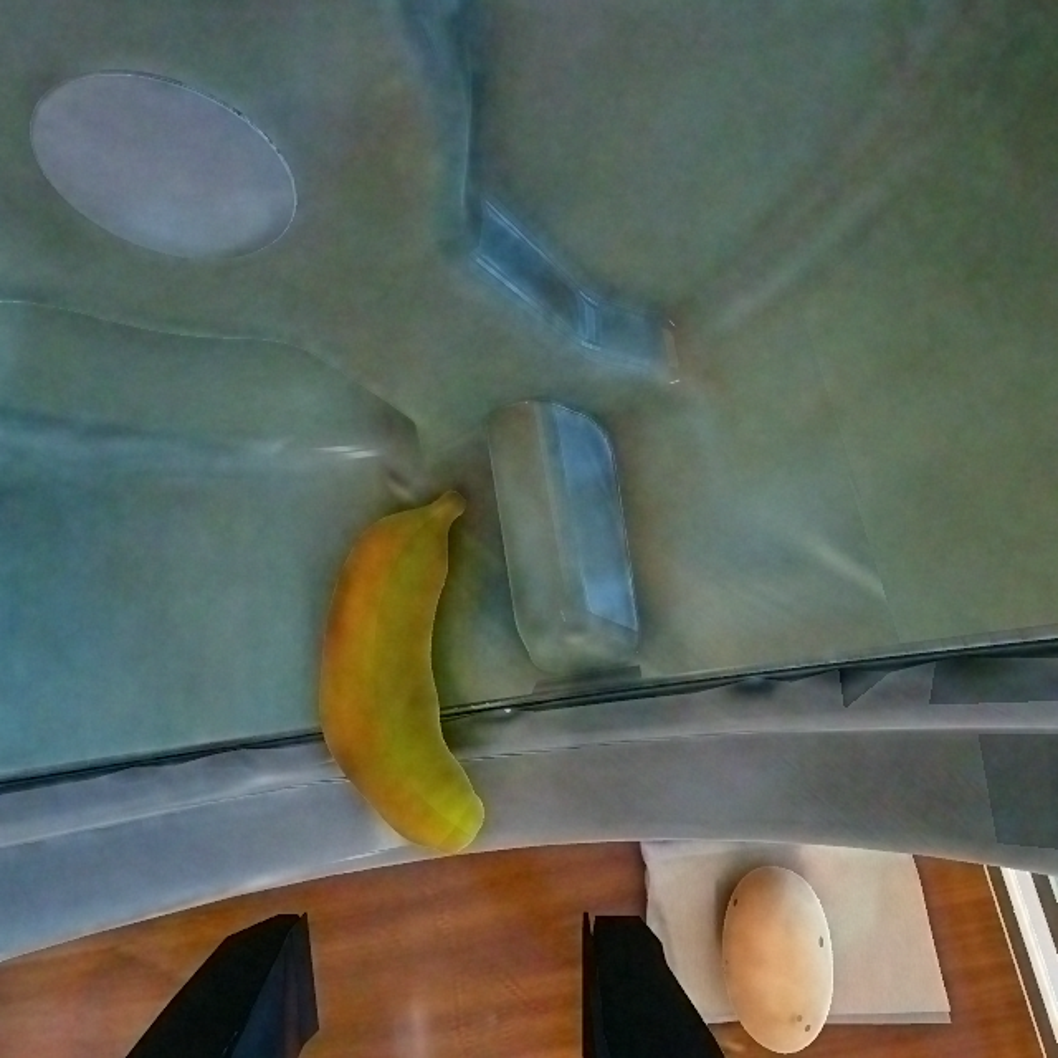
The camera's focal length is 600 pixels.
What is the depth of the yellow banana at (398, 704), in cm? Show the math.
Physical size ≈ 7.9 cm
Endpoints: (387, 516), (406, 839)
Size in pixels = √((406 − 387)² + (839 − 516)²) = 324 px
Distance = focal length × physical size / size in pixels = 600 × 7.9 / 324 = 14.6 cm
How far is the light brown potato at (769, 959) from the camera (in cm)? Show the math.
Physical size ≈ 3.9 cm
Endpoints: (722, 959), (832, 959)
Size in pixels = 832 − 722 = 110 px
Distance = focal length × physical size / size in pixels = 600 × 3.9 / 110 = 21.3 cm
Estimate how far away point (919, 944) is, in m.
0.246
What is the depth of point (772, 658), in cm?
12.7
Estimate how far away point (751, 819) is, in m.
0.145
